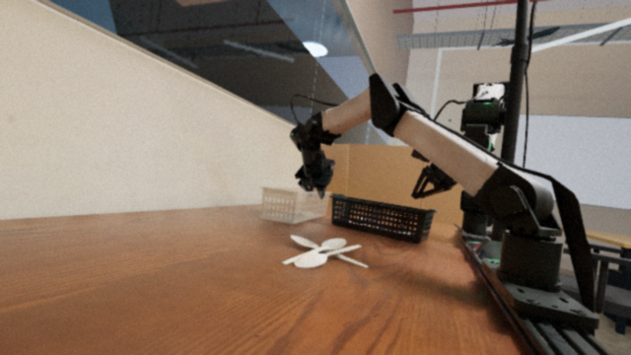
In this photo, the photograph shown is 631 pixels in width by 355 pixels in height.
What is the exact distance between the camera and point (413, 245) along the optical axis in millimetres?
737

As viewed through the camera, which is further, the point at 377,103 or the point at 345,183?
the point at 345,183

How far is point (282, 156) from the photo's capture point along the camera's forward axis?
134.4cm

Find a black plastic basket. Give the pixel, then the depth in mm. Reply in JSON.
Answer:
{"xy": [396, 209], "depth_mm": 771}

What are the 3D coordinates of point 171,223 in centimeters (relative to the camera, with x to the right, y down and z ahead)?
(-30.6, 9.7, 61.9)

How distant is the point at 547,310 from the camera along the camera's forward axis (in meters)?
0.289

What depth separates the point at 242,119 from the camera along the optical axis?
3.396ft

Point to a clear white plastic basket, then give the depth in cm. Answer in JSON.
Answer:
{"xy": [296, 207], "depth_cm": 79.5}

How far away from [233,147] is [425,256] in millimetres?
702

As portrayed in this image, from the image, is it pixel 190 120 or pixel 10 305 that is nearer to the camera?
pixel 10 305

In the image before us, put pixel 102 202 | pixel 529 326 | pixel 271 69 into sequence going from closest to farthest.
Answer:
pixel 529 326
pixel 102 202
pixel 271 69

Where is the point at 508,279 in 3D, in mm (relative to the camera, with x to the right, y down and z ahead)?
(242, 128, 366)

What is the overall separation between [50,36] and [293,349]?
2.133 ft

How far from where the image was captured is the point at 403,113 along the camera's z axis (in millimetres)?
533

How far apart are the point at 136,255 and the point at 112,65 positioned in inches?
17.52

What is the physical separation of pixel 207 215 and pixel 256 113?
487 mm

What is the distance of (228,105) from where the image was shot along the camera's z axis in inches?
37.73

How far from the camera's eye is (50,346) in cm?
19.3

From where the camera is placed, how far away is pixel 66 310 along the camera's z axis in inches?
9.41

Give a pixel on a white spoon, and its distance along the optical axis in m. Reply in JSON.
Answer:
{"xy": [299, 262], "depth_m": 0.436}
